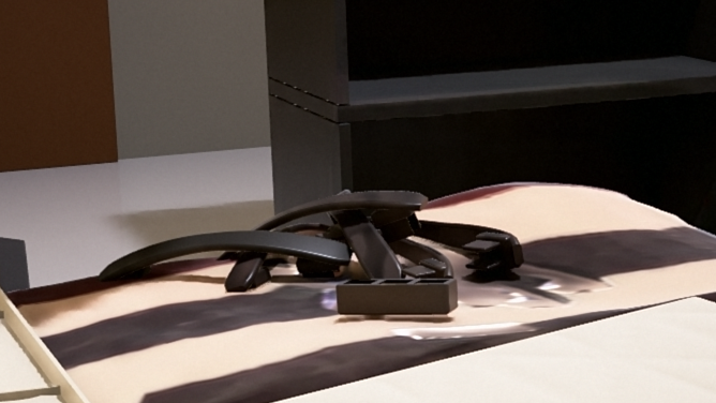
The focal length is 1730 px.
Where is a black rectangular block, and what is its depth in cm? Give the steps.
Location: (446, 290)
Endpoints: (336, 296), (457, 296)
Apparent size = 457 - 336 = 121 px
Real size: about 4.5 cm
Distance from the camera = focal length * real size / apparent size = 1730 * 4.5 / 121 = 64.3 cm
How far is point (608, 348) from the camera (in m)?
0.552
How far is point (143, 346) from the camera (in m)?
0.644
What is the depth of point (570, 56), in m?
2.049
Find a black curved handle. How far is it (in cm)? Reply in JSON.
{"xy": [134, 267], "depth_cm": 75.9}
